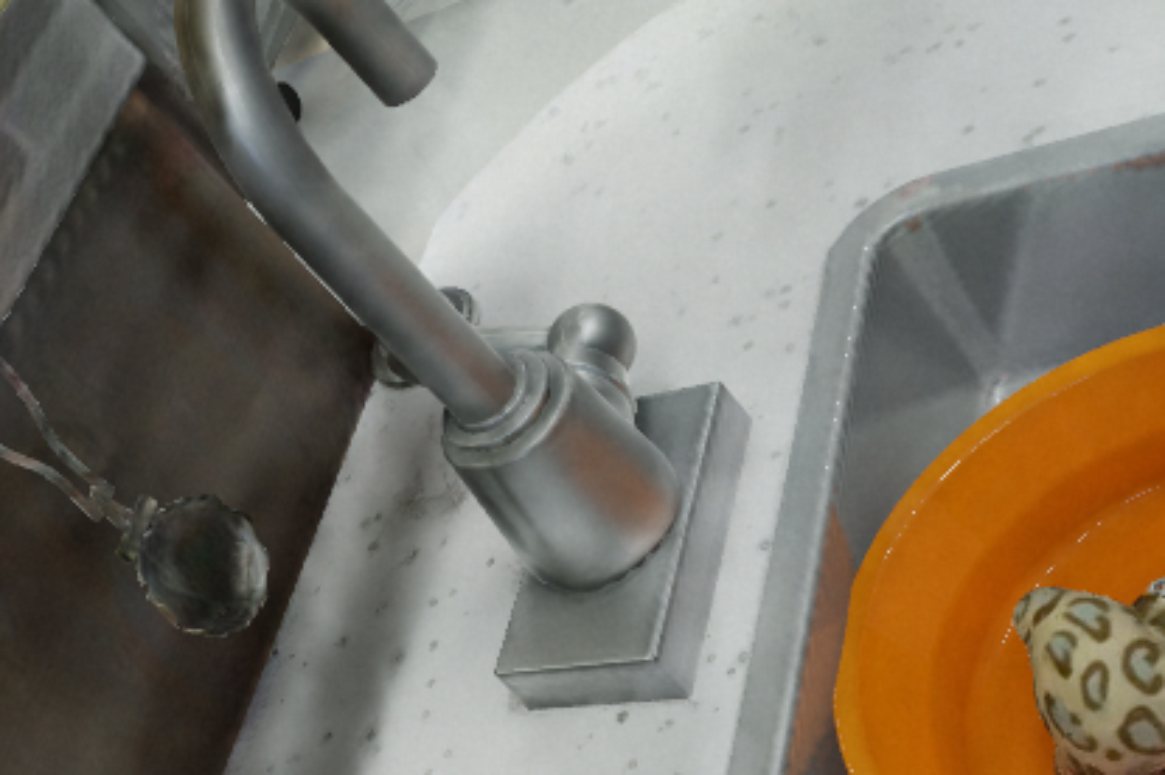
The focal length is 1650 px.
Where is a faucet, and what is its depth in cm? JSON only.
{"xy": [582, 473], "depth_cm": 40.8}
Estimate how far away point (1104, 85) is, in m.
0.462
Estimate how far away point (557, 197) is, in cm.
59.5
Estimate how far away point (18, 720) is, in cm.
45.7
